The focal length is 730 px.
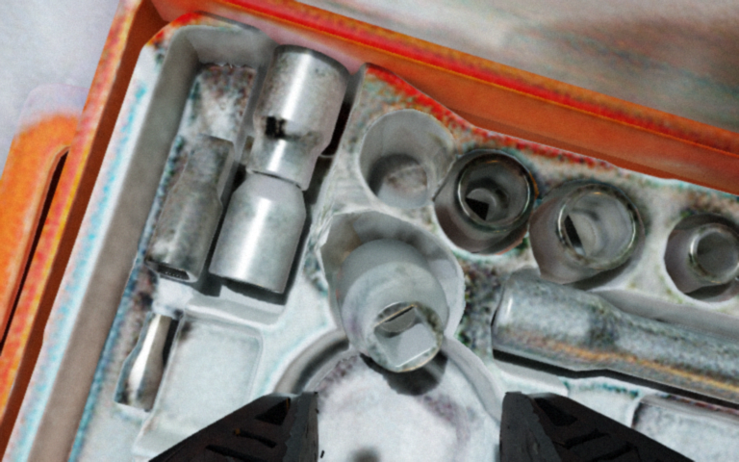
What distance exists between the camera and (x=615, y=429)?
0.213ft

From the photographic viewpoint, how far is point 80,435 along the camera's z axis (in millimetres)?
119

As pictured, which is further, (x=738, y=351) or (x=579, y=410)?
(x=738, y=351)

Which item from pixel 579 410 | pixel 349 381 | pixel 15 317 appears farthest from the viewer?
pixel 349 381

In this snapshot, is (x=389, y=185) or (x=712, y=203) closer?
(x=712, y=203)

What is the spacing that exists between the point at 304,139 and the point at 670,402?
7.9cm

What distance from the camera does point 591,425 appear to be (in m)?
0.066

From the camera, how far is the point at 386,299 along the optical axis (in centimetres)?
10.8

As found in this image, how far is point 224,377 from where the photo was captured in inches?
4.67

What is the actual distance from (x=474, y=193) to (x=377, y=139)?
0.068ft

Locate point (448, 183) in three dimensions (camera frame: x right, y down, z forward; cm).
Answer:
(1.4, -0.8, 12.3)

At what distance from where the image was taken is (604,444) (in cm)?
6.3

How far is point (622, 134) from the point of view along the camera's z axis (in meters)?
0.117

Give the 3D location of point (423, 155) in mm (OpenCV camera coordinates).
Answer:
(10, -14, 135)

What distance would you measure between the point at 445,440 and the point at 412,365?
2.9cm

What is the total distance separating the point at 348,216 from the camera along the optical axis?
0.399ft

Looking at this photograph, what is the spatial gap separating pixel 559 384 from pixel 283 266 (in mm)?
48

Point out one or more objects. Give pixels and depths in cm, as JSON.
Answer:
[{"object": "small grey socket adapter", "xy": [206, 161], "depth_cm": 12.0}, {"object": "silver socket adapter", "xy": [253, 252], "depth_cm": 11.7}]
